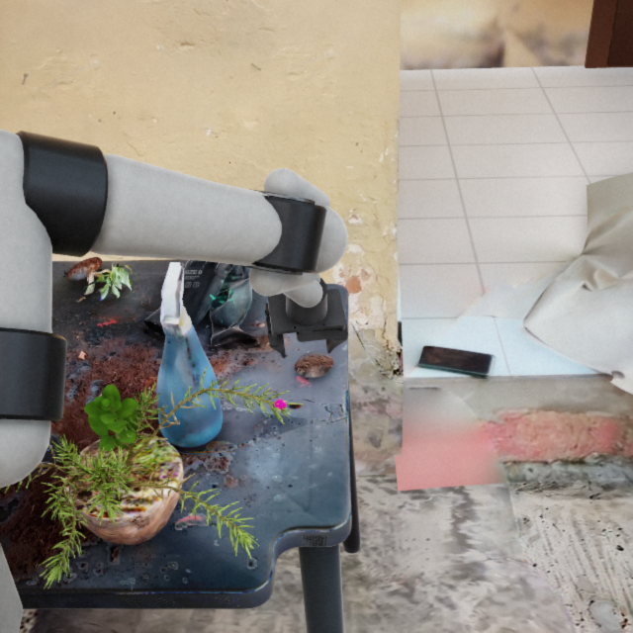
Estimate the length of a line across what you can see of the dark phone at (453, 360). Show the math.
Physical span ≈ 16.1 cm
Endpoints: (420, 355), (491, 366)
Apparent span = √((491 − 420)² + (366 − 355)²) = 72 px
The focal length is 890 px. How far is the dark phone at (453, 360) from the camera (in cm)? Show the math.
Distance = focal length × physical span ÷ apparent span = 890 × 16.1 ÷ 72 = 199.0 cm
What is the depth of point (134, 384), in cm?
131.6
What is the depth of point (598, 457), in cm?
207.3
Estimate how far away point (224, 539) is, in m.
1.071
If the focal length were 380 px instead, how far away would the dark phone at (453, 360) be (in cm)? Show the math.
Distance = focal length × physical span ÷ apparent span = 380 × 16.1 ÷ 72 = 85.0 cm
